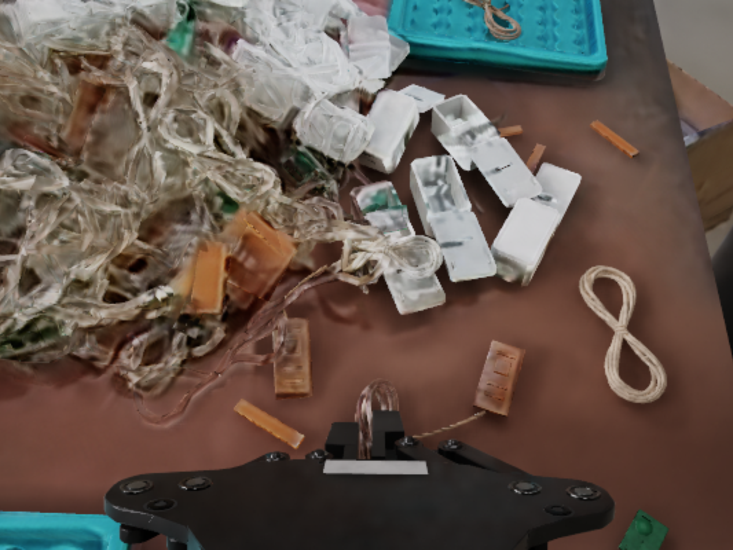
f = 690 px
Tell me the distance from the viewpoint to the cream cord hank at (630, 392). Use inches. 7.9 in
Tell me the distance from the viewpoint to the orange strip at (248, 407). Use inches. 7.9 in
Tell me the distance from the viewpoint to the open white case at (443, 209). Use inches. 9.6 in
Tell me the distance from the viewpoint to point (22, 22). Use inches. 9.2 in
